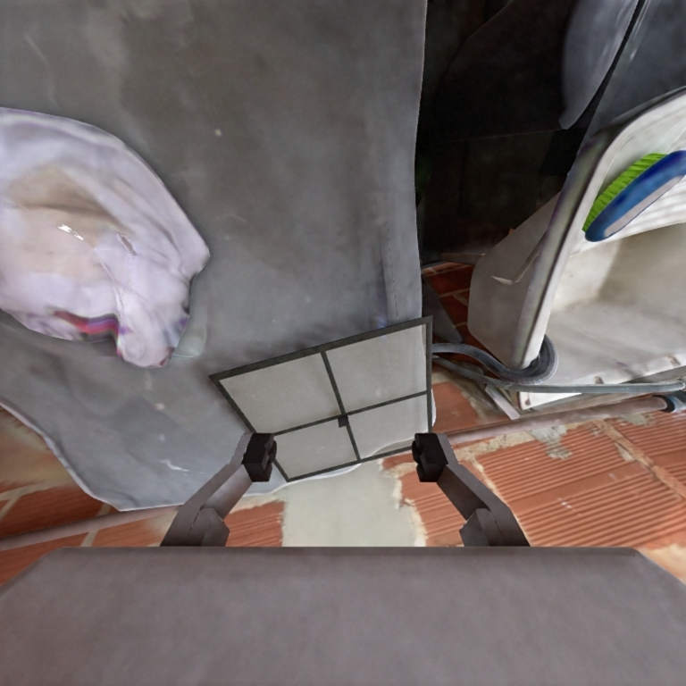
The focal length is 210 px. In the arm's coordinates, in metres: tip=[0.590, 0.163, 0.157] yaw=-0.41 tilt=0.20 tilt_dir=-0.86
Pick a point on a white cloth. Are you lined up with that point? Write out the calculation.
White cloth: at (80, 188)
Spot straight below the gripper: (317, 293)
Error right in the image ≈ -0.172 m
Error up in the image ≈ 0.104 m
Image right, in the arm's axes = (cos(yaw), sin(yaw)) = (cos(-0.41), sin(-0.41)) = (0.917, -0.399)
Image up, in the arm's axes = (-sin(yaw), cos(yaw)) = (0.399, 0.917)
Move = error right * image right + error up * image up = -0.172 * (0.917, -0.399) + 0.104 * (0.399, 0.917) = (-0.116, 0.164) m
Target = tip + move = (0.590, 0.163) + (-0.116, 0.164) = (0.474, 0.327) m
Length of the move = sqrt((-0.116)^2 + 0.164^2) = 0.201 m
Lined up (within 0.02 m)? 0.201 >= 0.02, so no
